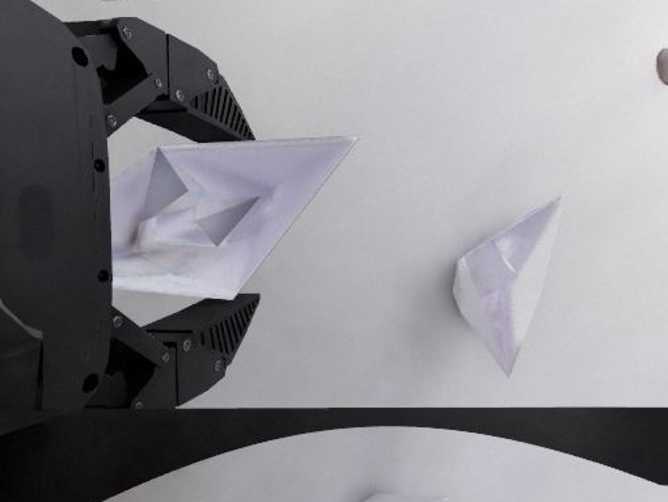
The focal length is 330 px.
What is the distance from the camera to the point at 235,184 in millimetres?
210

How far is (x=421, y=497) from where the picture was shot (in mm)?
293

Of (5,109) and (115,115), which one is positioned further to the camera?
(115,115)

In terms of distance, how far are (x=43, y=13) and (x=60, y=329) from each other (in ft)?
0.195

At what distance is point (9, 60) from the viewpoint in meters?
0.058

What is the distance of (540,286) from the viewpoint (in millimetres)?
316

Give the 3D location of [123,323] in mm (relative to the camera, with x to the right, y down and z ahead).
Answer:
(-59, 20, 103)

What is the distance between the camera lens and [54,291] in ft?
0.223

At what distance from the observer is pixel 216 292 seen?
7.30 inches

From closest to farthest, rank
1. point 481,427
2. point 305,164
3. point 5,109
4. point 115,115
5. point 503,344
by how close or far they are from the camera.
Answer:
1. point 481,427
2. point 5,109
3. point 115,115
4. point 305,164
5. point 503,344

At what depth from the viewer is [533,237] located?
1.021ft

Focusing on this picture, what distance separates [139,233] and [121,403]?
11.7 centimetres

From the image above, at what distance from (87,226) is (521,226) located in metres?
0.346

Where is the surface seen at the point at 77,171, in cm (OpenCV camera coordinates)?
(-5.1, -1.7, 7.1)

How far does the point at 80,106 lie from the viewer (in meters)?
0.071

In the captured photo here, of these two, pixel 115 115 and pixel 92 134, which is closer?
pixel 92 134

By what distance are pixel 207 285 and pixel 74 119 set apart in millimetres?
130
